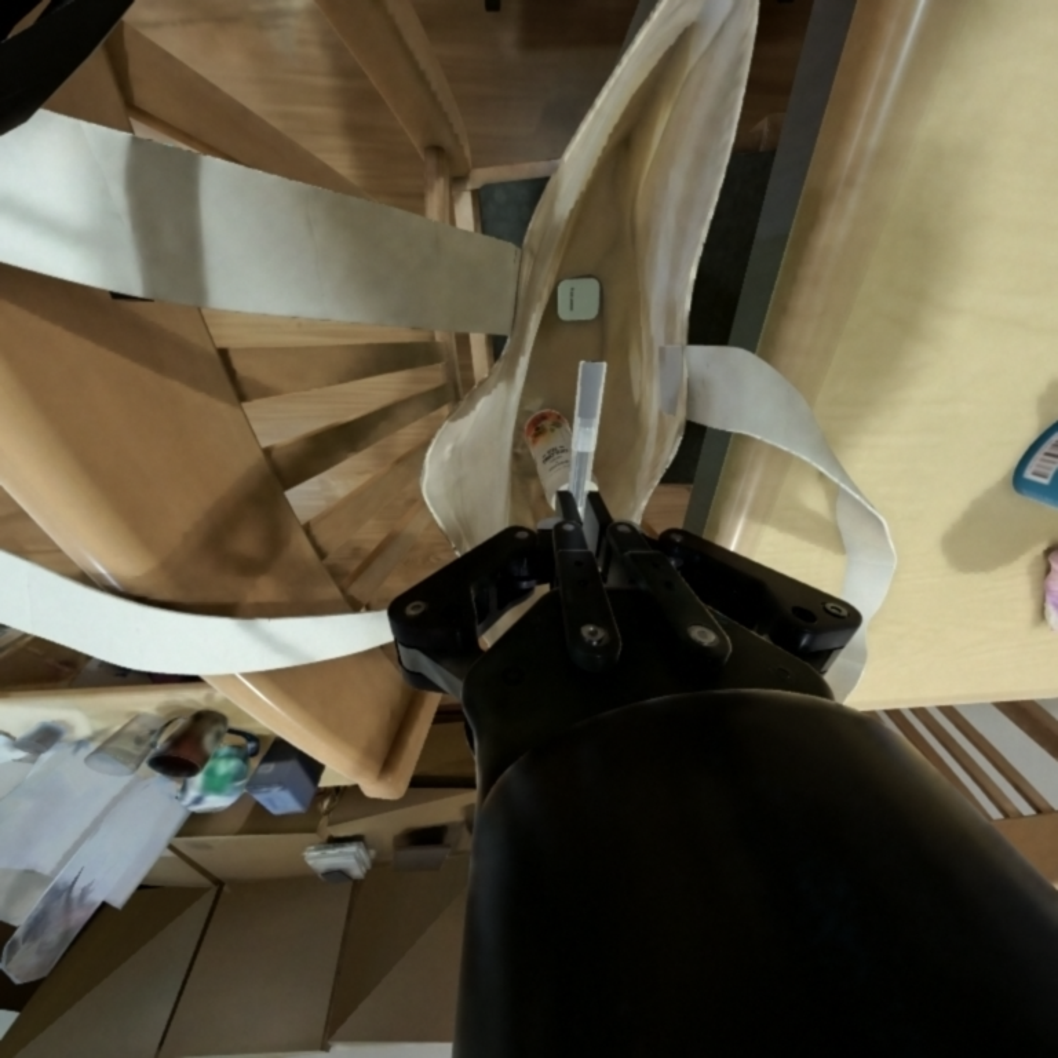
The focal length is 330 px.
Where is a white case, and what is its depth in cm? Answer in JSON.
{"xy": [579, 298], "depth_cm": 41.7}
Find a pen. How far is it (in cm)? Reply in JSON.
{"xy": [582, 477], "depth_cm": 15.5}
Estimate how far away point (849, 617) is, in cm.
8.7
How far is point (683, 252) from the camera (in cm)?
13.7
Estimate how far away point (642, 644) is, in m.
0.080
